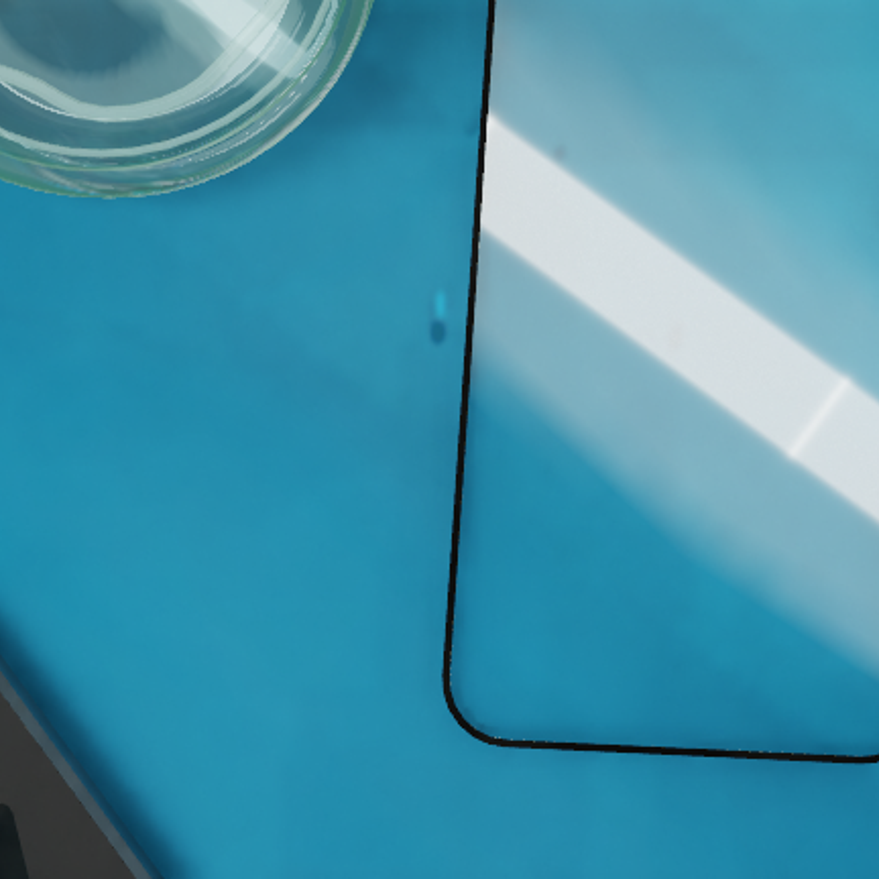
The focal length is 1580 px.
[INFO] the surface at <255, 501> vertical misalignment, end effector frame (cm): down 3.5
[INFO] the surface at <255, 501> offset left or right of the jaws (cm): left 5.1
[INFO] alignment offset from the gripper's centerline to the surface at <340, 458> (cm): left 3.9 and down 3.1
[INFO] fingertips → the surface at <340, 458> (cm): 13.2
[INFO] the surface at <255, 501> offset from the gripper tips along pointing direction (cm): 11.8
